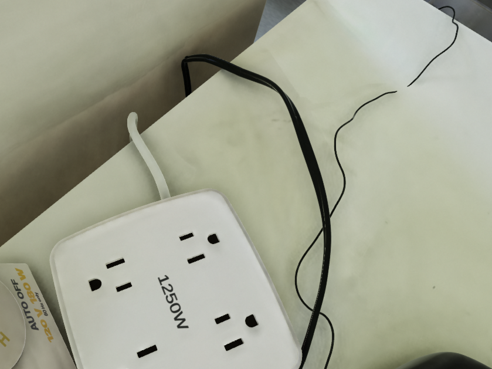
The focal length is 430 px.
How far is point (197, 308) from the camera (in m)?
0.207
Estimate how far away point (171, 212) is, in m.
0.227
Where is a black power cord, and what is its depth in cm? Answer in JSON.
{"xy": [327, 237], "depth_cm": 23.2}
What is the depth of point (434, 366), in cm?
20.6
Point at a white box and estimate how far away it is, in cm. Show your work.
Pixel: (125, 281)
Opposite edges: (72, 352), (270, 278)
Span in pixels = sqrt((270 - 72)^2 + (352 - 278)^2) = 211 px
Actual span ≈ 10.0 cm
Depth = focal length * actual span / span in pixels = 430 * 10.0 / 211 = 20.4 cm
